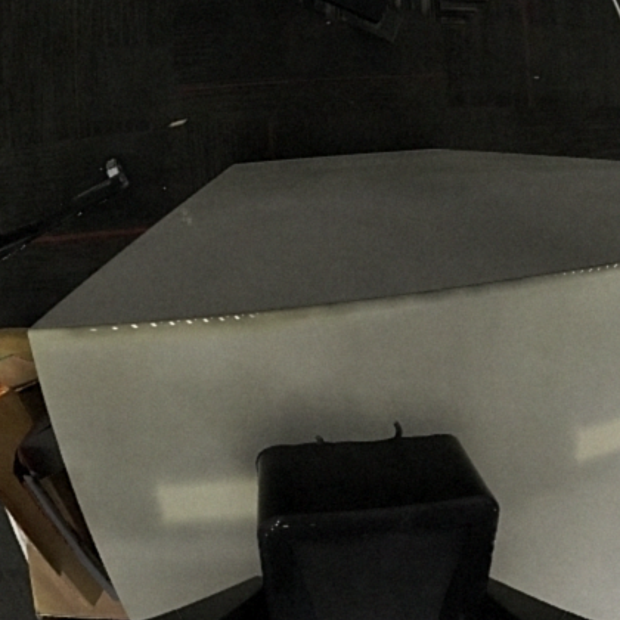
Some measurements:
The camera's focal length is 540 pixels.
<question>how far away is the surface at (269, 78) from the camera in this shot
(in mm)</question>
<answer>1095 mm or so.</answer>
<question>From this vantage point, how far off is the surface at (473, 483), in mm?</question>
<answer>About 104 mm from the camera.</answer>
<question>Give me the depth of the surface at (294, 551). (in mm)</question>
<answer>It's 100 mm away.</answer>
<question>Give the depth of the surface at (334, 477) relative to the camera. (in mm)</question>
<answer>Maybe 110 mm.</answer>
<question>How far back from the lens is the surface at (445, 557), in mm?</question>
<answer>The depth is 103 mm.</answer>
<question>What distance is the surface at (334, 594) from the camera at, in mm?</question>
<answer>Approximately 105 mm.</answer>
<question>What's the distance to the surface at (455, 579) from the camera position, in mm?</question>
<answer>Roughly 106 mm from the viewpoint.</answer>
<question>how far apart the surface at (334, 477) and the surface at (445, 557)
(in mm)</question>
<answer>About 29 mm.</answer>
